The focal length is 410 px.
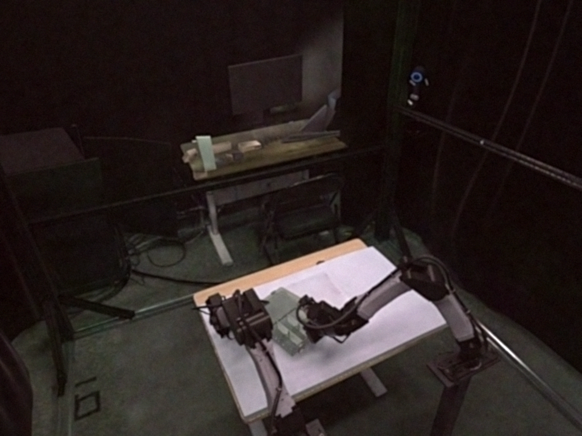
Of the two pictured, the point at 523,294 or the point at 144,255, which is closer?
the point at 523,294

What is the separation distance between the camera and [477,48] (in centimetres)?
199.4

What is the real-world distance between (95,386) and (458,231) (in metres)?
2.081

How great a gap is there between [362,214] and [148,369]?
5.568 feet

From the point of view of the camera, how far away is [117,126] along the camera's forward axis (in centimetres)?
266.0

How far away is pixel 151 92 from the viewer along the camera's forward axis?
265.2 cm

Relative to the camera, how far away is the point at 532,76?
1769 millimetres

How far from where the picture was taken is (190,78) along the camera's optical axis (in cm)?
271.1

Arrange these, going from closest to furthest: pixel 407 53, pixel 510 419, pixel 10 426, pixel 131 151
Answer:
1. pixel 10 426
2. pixel 510 419
3. pixel 407 53
4. pixel 131 151

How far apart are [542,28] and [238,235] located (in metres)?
2.156

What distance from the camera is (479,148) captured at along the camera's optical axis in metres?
2.111

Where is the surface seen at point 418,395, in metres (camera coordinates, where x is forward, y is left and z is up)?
(1.898, -0.593, -0.829)

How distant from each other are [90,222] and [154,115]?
2.879ft

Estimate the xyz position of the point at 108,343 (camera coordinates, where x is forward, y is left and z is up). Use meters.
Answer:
(2.220, 0.995, -0.684)

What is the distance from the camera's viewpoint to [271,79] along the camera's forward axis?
2.749 m

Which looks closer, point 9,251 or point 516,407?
point 516,407

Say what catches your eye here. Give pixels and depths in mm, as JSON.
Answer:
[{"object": "folding chair", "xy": [299, 207], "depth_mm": 2516}]

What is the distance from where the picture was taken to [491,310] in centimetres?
231.5
